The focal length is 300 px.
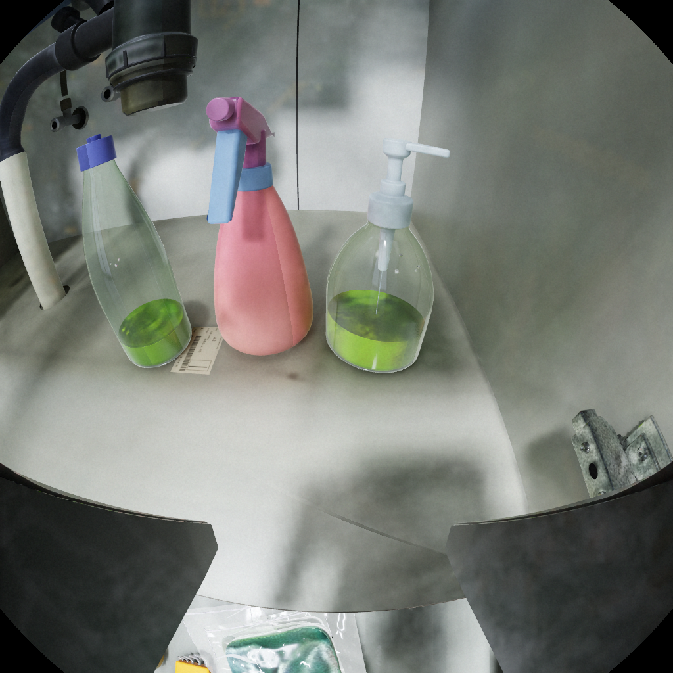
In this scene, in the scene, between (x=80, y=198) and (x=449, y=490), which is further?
(x=80, y=198)

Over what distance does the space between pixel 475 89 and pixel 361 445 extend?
351 millimetres

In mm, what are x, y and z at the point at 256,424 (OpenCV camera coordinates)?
(-58, 64, 204)

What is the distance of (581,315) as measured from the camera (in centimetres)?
12.8

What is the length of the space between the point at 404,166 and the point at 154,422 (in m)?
0.52

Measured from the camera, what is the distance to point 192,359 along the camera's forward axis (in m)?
0.25

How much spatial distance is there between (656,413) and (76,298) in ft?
1.90

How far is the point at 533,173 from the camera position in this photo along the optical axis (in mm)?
157

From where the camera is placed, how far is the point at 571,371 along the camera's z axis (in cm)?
13.5

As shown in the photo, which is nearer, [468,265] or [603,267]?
[603,267]

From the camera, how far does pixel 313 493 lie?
169 mm

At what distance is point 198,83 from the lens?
1.114 ft

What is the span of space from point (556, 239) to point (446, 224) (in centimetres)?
20.7

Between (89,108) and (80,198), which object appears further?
(80,198)

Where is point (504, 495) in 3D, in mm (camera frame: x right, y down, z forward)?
(116, 110, 162)

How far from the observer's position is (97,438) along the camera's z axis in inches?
7.00

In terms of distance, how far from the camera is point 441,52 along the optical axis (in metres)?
0.26
